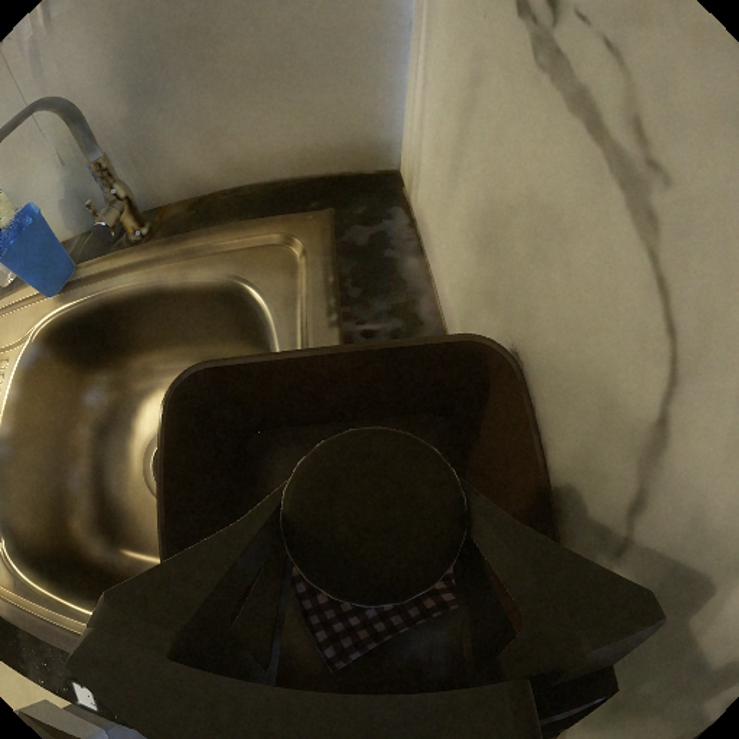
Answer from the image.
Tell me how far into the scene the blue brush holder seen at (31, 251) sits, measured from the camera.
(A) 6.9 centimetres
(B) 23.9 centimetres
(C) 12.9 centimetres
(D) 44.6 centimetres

B

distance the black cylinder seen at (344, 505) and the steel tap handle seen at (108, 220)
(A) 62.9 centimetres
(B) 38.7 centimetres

B

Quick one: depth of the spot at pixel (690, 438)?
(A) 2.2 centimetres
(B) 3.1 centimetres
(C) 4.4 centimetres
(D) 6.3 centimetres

D

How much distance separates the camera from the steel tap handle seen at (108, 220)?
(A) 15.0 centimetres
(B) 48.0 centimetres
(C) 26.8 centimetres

C

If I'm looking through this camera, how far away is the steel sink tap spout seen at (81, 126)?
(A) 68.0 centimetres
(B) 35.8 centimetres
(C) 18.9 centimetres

C

